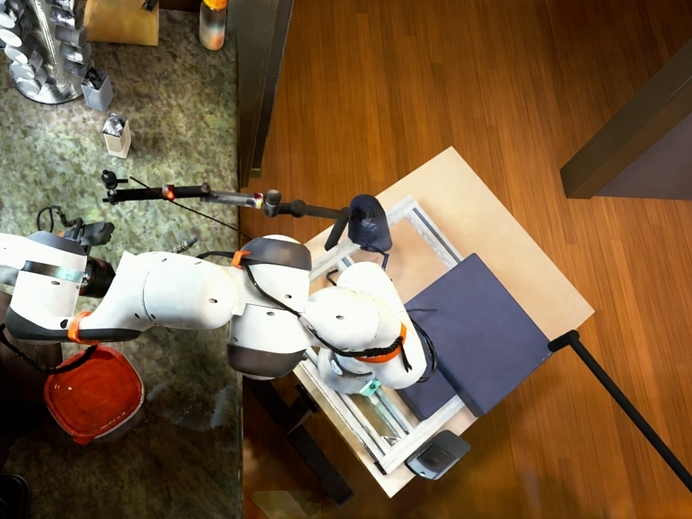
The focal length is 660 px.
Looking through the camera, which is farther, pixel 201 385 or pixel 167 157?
pixel 167 157

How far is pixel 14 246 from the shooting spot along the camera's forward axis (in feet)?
3.60

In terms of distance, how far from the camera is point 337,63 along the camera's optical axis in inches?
117.22

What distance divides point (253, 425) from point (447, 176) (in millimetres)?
1099

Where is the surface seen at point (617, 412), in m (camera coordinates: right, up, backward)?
(1.084, -0.612, -2.611)

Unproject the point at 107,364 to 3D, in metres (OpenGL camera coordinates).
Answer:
(-0.466, -0.205, -1.308)

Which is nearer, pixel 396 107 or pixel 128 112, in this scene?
pixel 128 112

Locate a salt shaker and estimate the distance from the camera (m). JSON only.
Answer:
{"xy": [91, 80], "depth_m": 1.537}

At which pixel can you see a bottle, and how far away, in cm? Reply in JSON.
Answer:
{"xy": [211, 21], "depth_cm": 164.7}

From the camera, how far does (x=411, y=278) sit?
1740 millimetres

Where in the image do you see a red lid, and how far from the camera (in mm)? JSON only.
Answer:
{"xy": [98, 407], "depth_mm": 1276}

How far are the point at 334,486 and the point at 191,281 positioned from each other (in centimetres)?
145.6

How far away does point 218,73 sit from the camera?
1729 mm

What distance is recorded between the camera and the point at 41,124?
1.57 m

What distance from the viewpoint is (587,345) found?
2.70 meters

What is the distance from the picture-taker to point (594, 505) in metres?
2.45

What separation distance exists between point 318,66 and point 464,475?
71.66 inches

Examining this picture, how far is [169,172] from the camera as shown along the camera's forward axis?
1593 mm

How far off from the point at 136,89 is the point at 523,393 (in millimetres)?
1776
